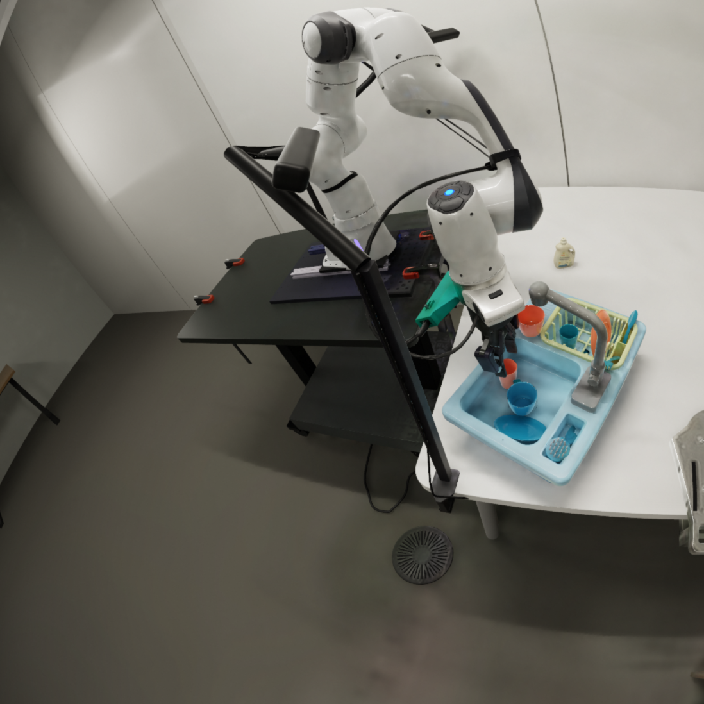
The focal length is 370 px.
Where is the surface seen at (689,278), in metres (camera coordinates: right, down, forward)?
(0.899, -0.195, 0.693)

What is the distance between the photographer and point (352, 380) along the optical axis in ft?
5.16

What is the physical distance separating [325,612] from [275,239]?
146.2 centimetres

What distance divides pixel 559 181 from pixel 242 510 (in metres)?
1.94

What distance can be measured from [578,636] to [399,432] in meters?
0.96

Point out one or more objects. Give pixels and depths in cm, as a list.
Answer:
- blue plate (511, 422): 63.3 cm
- blue cup (519, 396): 66.9 cm

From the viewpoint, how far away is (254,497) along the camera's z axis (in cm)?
158.8

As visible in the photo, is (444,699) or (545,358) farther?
(444,699)

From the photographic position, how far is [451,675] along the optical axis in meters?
0.83

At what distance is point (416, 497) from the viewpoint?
131.8 centimetres

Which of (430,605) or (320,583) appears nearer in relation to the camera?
(430,605)

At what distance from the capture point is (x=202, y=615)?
1.24 meters

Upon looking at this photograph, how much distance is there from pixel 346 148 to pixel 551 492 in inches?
33.77

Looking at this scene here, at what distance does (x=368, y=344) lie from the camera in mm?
853

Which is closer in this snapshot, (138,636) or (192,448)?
(138,636)

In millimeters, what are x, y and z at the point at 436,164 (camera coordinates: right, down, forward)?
(335, -760, 1354)

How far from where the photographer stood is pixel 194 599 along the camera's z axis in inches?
51.57

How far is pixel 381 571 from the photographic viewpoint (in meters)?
1.17
